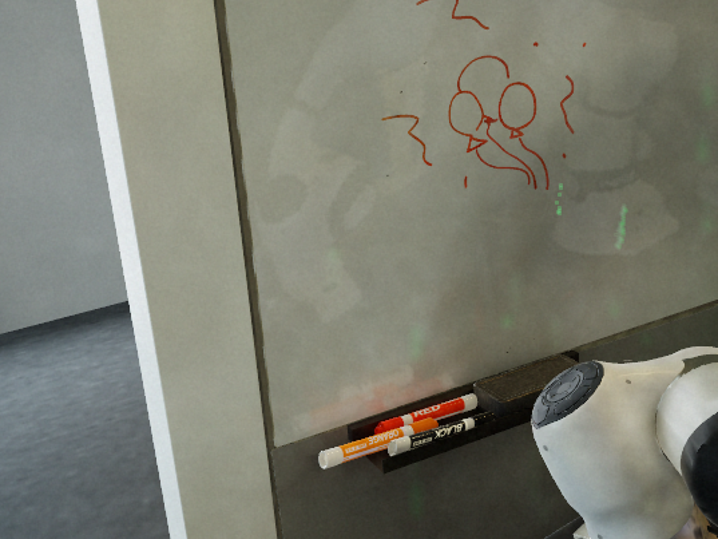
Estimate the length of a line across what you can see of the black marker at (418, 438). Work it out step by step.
Actual size ~ 9.7 cm
Endpoints: (387, 449), (473, 419)
Apparent size = sqrt((473 - 387)**2 + (449 - 419)**2) = 91 px
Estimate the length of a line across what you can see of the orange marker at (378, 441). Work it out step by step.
Actual size ~ 10.5 cm
Endpoints: (319, 461), (413, 430)
Apparent size = sqrt((413 - 319)**2 + (461 - 430)**2) = 99 px
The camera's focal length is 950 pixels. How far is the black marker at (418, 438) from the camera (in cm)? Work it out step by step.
Depth = focal length * actual size / apparent size = 950 * 9.7 / 91 = 101.3 cm
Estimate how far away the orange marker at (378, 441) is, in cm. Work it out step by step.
Depth = focal length * actual size / apparent size = 950 * 10.5 / 99 = 100.8 cm
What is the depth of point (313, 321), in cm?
96.9
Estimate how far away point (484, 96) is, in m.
0.961
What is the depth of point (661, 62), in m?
1.040
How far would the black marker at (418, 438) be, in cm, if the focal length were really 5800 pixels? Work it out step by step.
Depth = focal length * actual size / apparent size = 5800 * 9.7 / 91 = 618.2 cm
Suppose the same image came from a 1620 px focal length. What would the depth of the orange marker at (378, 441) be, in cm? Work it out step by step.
Depth = focal length * actual size / apparent size = 1620 * 10.5 / 99 = 171.8 cm
